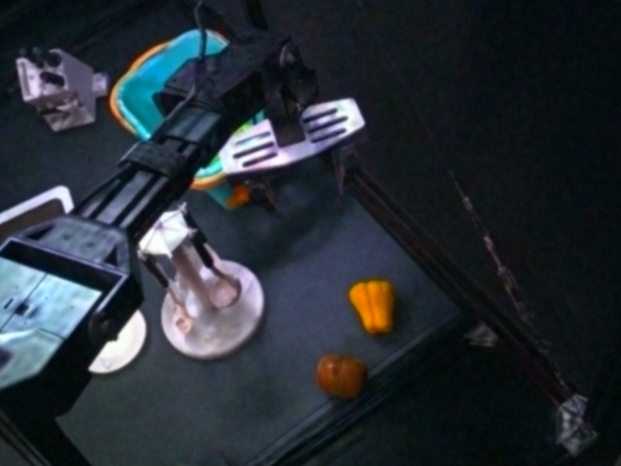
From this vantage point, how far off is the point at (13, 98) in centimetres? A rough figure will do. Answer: 122cm.
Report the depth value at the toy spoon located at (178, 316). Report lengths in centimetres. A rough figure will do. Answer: 88cm.
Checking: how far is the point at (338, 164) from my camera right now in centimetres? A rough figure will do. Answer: 78cm.
